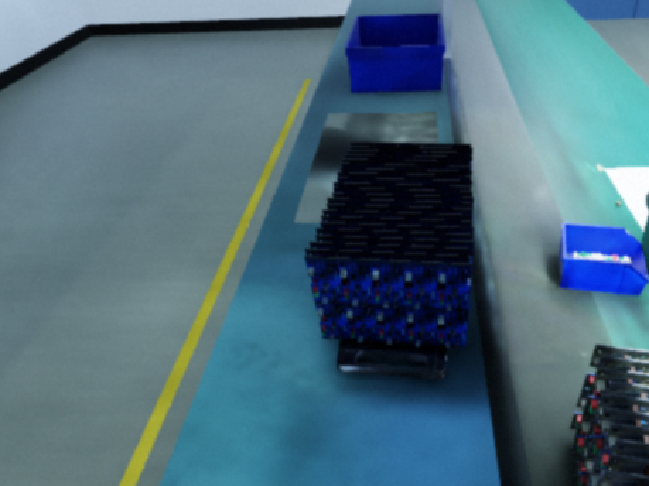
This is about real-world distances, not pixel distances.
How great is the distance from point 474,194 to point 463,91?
60.9 centimetres

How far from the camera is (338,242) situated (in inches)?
30.00

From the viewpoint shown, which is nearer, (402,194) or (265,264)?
(402,194)

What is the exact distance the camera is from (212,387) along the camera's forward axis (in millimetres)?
807

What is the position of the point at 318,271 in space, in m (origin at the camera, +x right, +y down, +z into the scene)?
(-0.006, 0.036, 0.740)

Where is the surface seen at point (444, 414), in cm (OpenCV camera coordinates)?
(15.0, 21.4, 72.8)

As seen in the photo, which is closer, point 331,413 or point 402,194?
point 331,413

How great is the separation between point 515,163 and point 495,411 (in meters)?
0.711

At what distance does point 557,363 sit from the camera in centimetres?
78.0

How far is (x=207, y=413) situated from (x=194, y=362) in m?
1.167

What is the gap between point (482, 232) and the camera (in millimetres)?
1065

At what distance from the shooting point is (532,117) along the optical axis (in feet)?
4.871

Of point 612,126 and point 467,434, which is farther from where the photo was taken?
point 612,126

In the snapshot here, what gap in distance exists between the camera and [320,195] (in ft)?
4.043

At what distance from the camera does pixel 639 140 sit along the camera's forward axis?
132.7 centimetres

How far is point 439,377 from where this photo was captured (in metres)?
0.766

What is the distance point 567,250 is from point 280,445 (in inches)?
22.92
